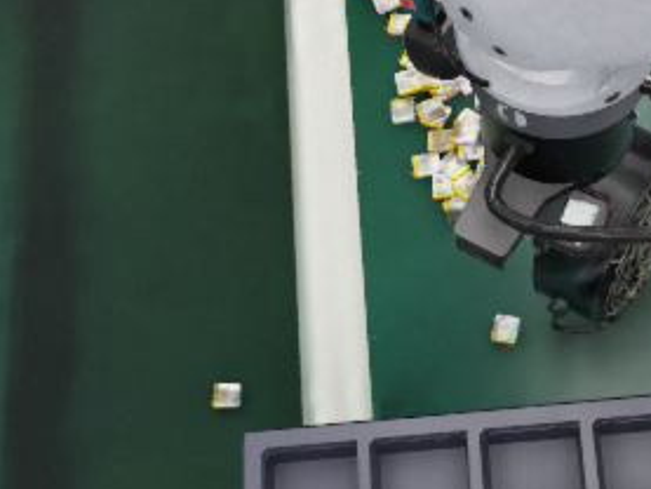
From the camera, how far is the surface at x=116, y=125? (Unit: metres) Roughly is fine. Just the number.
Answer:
1.19
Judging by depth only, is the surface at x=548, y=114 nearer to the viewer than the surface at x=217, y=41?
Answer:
yes
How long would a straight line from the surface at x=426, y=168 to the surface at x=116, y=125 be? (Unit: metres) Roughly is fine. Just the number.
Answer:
0.25
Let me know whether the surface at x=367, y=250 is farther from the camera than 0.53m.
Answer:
yes
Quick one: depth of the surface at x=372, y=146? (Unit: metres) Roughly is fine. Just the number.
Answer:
1.13
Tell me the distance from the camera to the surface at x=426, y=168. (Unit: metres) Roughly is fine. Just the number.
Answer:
1.11
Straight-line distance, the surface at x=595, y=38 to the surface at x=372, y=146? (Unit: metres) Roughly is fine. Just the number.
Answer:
0.62
